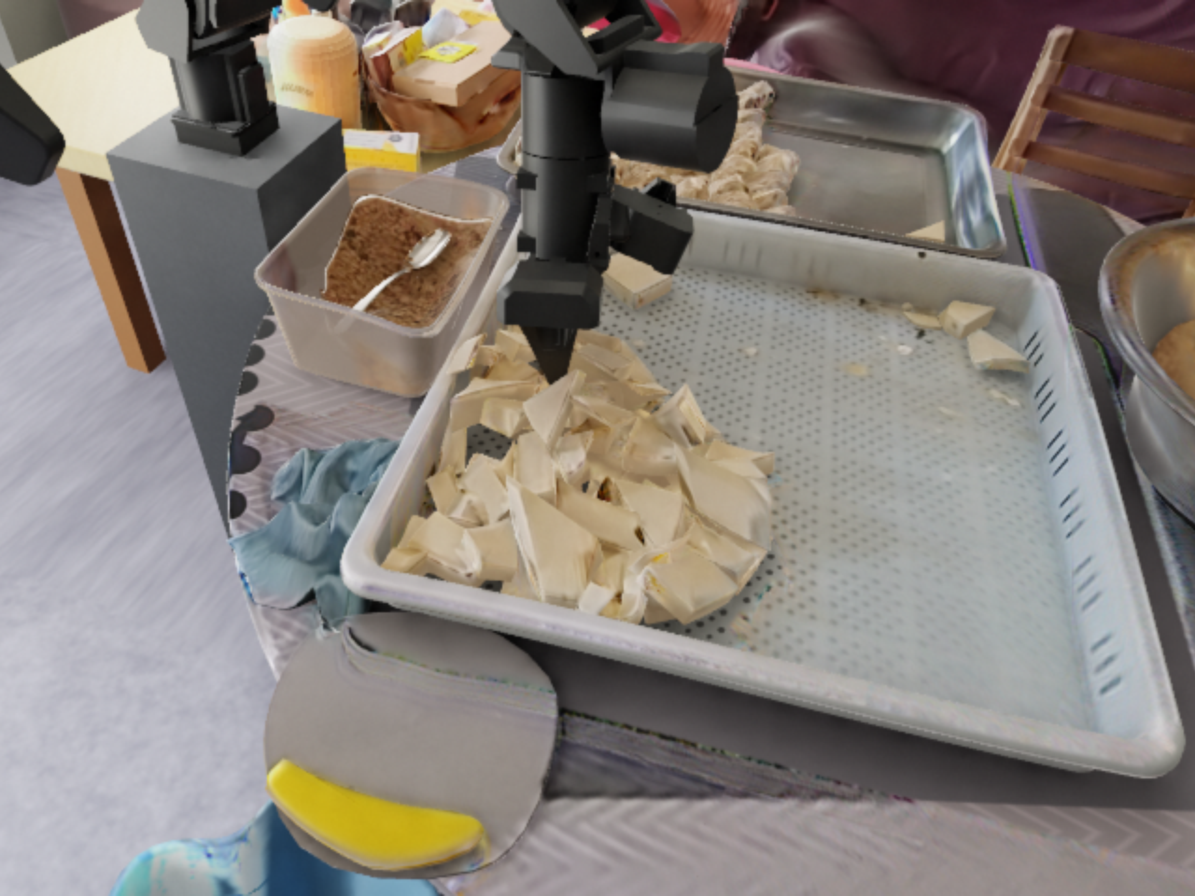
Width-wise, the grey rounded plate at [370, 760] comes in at 0.159 m.
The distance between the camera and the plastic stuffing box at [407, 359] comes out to 0.629 m.
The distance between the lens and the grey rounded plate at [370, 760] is 0.462 m.
